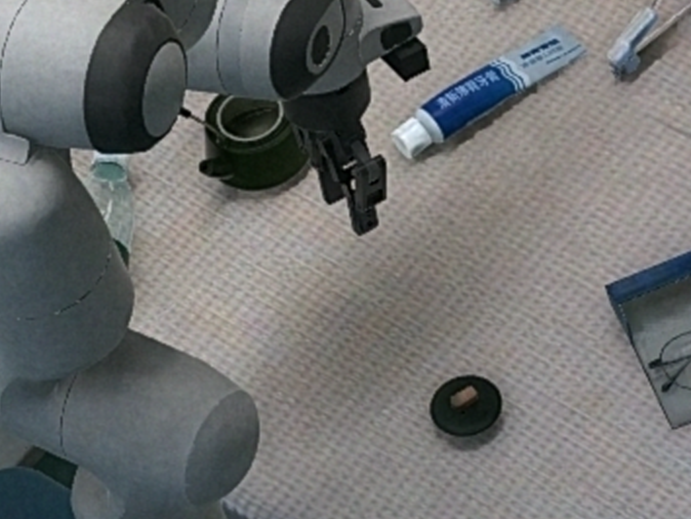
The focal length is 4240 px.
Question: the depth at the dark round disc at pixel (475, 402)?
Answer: 353 centimetres

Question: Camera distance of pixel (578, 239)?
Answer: 364 centimetres

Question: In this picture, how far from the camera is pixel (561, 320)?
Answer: 359 centimetres

